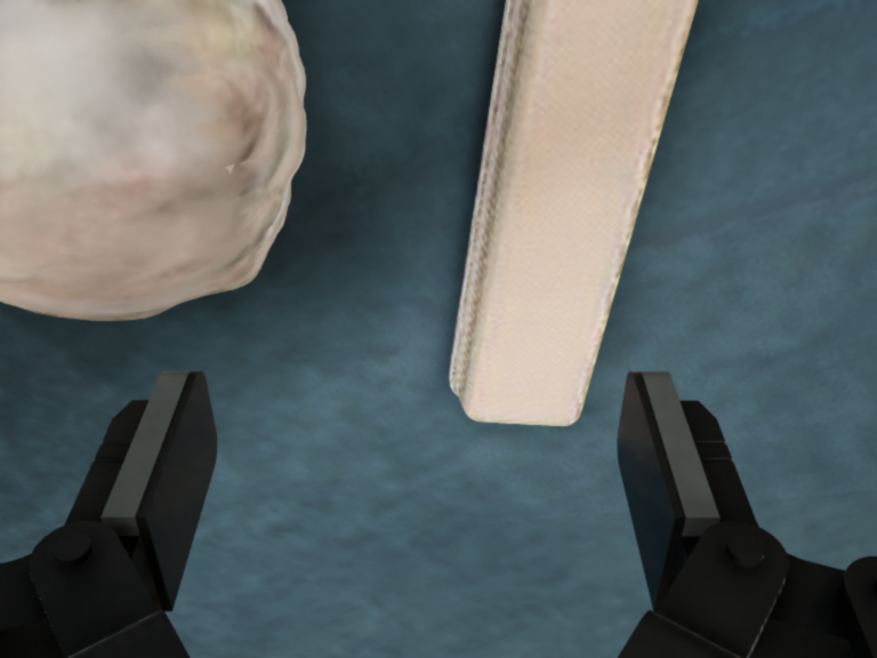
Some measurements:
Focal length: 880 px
1. Tell me if the tool tip is pointed at the long case near (592,162) with no more than 2 centimeters of miss.
no
2. From the jaws, how far left or right is the surface at (852,380)? Tell me briefly.
16.6 centimeters right.
3. Measured only along the gripper's pointing direction, how far away from the fingertips is the long case near (592,162)? Tell me briefly.
Estimated 10.6 centimeters.
4. Does aligning the hand with the surface at (830,361) involve moving right?
yes
5. How far sideways must you move the gripper to be aligned with the surface at (283,198)? Tell me briefly.
Estimate: 3.7 centimeters left.
6. What is the forward (approach-axis) distance from the jaw tips to the surface at (852,380)? Tell me briefly.
Estimated 14.0 centimeters.
7. Teleop check — nudging the hand 3 centimeters forward, would it still be short of the surface at (283,198)?
yes
